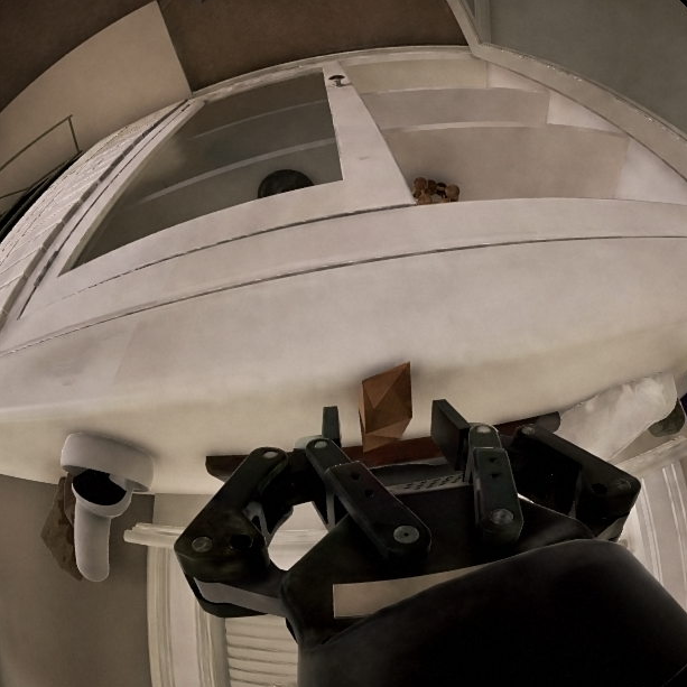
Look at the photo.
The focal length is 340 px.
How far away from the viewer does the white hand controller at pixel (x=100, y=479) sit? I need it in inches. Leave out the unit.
9.5
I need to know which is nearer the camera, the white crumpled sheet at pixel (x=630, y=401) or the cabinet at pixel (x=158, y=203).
white crumpled sheet
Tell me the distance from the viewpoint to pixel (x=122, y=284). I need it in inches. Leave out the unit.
10.3
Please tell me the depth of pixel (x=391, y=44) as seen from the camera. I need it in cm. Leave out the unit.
81.6
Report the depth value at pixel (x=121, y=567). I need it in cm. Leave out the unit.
36.3
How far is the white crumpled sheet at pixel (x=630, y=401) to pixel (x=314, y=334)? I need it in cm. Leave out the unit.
27.6
